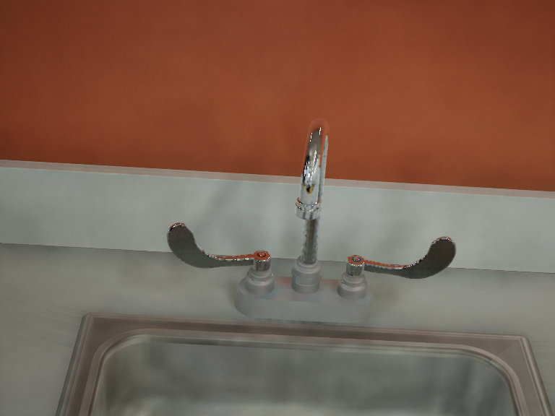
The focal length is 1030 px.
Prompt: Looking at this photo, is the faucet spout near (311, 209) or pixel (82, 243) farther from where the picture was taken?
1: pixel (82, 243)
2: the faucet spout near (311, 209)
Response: 1

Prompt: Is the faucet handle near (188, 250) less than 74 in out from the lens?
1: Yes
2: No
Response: 1

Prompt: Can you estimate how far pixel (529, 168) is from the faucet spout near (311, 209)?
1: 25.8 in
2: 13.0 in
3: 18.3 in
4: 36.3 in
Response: 2

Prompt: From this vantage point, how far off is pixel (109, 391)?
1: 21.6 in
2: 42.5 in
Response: 2

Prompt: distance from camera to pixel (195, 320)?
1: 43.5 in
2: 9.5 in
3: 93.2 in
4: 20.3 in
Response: 1

